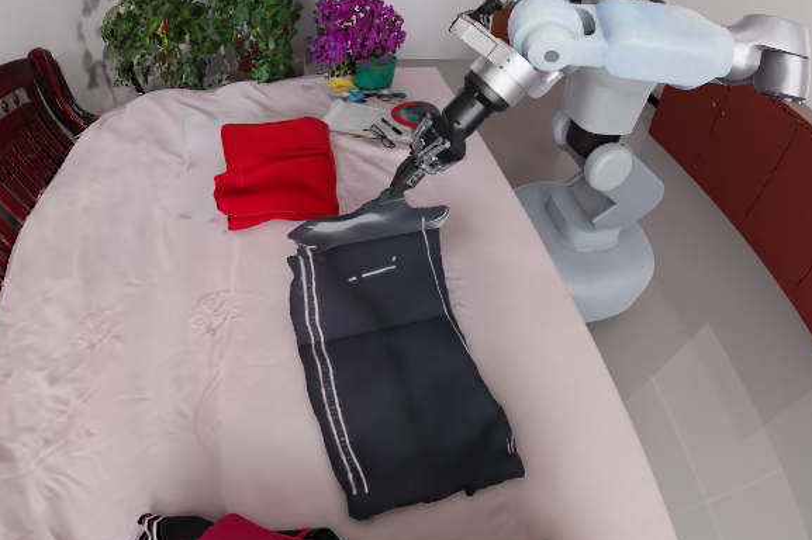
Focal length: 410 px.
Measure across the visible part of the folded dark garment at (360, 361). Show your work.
Physical size ≈ 28.7 cm
Edges: (305, 377), (462, 332)
Apparent size = √((462 - 305)² + (377 - 332)²) = 163 px
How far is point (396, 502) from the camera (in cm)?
49.8
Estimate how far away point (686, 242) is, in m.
1.71
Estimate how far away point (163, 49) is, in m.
1.20
